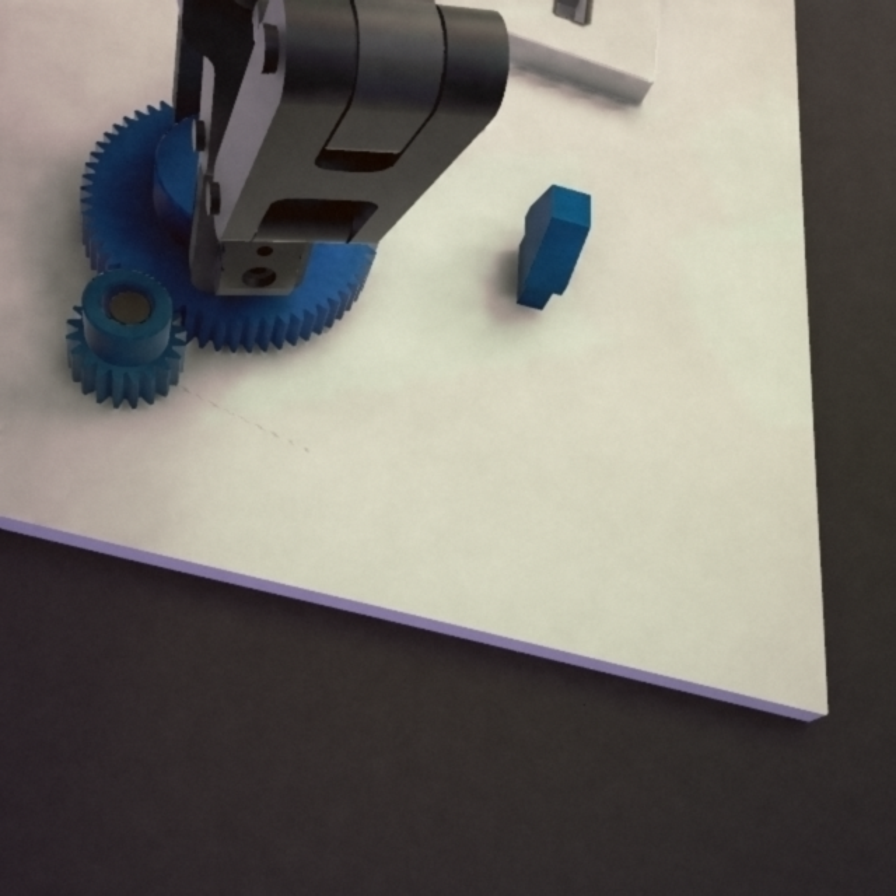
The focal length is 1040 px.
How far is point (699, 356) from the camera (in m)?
0.250
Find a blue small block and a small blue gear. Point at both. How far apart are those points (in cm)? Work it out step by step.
Blue small block: pixel (560, 219), depth ≈ 22.2 cm
Small blue gear: pixel (133, 361), depth ≈ 19.2 cm
Gap across the image ≈ 8.9 cm
Depth gap = 22.2 - 19.2 = 3.0 cm
Straight-line distance = √(gap across the image² + depth gap²) = √(8.9² + 3.0²) = 9.4 cm
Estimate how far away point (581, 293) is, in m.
0.248
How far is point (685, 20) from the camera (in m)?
0.311
